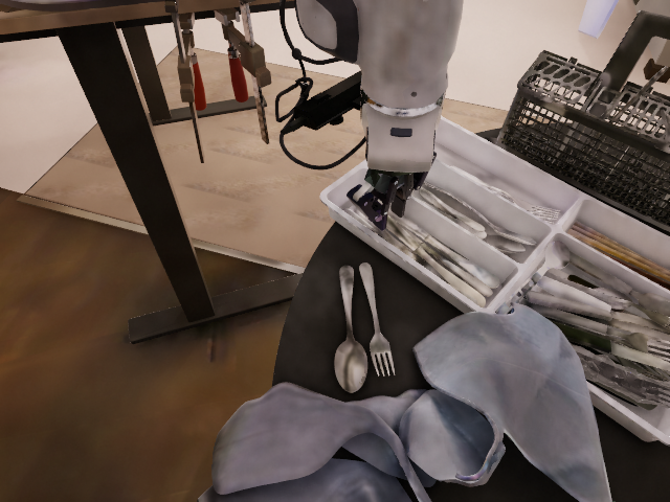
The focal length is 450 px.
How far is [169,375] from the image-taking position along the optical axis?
1.257 meters

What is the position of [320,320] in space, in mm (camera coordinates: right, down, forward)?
(-18, 88, 563)

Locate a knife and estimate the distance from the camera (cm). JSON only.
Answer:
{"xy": [453, 282], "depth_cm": 58.7}

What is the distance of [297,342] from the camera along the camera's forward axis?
543 mm

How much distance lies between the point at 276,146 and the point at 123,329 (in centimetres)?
94.4

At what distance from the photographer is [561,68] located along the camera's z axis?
2.210 feet

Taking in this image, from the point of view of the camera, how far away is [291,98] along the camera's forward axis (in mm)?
2083

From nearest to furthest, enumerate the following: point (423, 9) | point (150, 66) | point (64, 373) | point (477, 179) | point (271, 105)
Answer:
1. point (423, 9)
2. point (477, 179)
3. point (64, 373)
4. point (150, 66)
5. point (271, 105)

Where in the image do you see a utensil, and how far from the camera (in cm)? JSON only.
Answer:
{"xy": [665, 321], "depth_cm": 53.8}

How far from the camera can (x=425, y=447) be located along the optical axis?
42.8 centimetres

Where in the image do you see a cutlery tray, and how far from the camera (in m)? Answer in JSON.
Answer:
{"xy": [536, 190], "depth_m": 0.702}

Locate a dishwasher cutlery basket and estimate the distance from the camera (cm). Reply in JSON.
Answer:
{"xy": [643, 25], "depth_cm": 59.6}

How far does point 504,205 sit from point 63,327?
4.248 feet

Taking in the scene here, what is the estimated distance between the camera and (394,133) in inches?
17.17

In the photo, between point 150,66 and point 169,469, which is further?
point 150,66

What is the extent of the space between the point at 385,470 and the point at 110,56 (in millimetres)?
703

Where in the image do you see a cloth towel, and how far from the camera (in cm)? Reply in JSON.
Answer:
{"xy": [273, 440], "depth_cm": 44.1}

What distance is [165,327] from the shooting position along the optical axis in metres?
1.327

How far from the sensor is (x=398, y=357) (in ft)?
1.760

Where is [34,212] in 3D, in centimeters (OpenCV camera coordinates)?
(-108.1, -13.7, 160.2)

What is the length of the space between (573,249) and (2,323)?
152.1 centimetres

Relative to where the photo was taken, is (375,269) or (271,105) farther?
(271,105)
